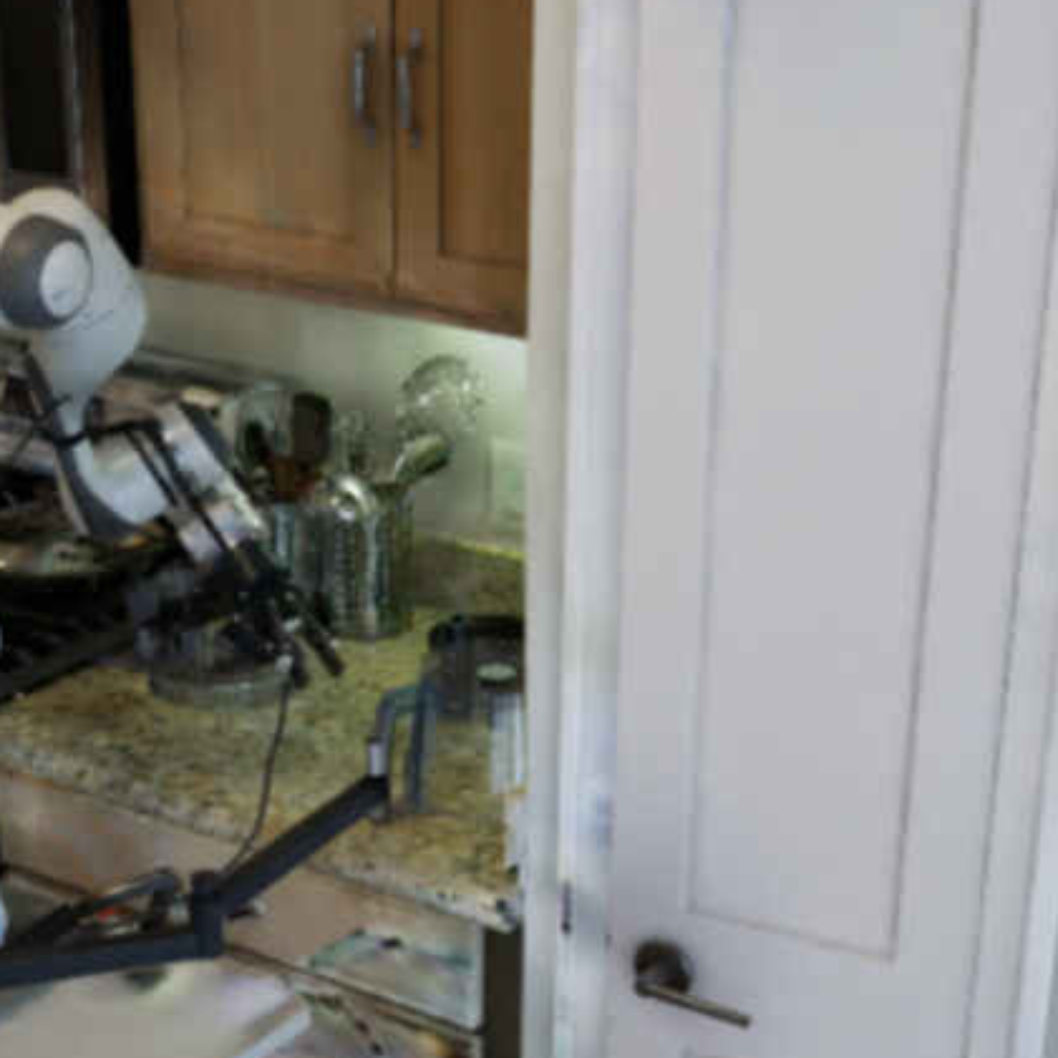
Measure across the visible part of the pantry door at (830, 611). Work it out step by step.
Real size ~ 36.4 cm
Opposite edges: (619, 604), (1012, 617)
Size in the image = sqrt((1012 - 619)**2 + (617 - 604)**2) = 393 px
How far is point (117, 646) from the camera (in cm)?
266.9
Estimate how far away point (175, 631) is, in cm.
225.3
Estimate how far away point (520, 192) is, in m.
2.25
